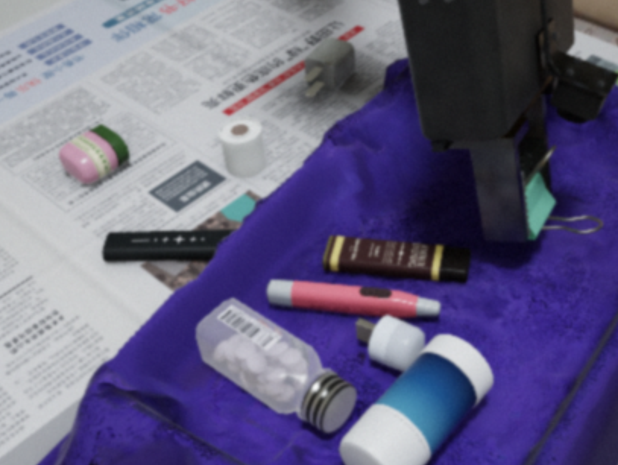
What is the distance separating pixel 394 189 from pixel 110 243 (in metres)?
0.18

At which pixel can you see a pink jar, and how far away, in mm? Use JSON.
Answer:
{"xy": [85, 164], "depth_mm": 628}

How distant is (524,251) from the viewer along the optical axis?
1.787 ft

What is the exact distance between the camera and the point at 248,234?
538 millimetres

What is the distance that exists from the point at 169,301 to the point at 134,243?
3.48 inches

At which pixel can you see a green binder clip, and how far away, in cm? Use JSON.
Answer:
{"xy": [536, 189], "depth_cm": 53.1}

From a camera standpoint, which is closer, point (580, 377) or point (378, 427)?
point (378, 427)

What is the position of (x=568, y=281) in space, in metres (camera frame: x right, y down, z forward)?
(0.143, 0.027, 0.527)

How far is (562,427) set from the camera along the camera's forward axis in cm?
42.0

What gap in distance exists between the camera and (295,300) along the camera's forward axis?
1.715 feet

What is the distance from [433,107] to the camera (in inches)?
17.49

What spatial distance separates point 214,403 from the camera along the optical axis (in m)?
0.49

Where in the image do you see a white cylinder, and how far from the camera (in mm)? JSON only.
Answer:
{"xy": [246, 158], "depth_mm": 620}

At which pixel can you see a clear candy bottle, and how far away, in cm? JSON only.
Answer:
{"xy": [280, 366], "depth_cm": 46.5}

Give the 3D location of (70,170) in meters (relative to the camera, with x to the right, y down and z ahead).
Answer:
(-0.159, -0.041, 0.642)

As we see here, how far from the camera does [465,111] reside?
438mm

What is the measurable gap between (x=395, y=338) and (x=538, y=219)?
0.11 m

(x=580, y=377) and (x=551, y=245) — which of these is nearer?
(x=580, y=377)

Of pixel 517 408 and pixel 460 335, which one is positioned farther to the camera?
pixel 460 335

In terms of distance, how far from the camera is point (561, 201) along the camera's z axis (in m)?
0.57

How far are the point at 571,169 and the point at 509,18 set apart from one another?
0.18m
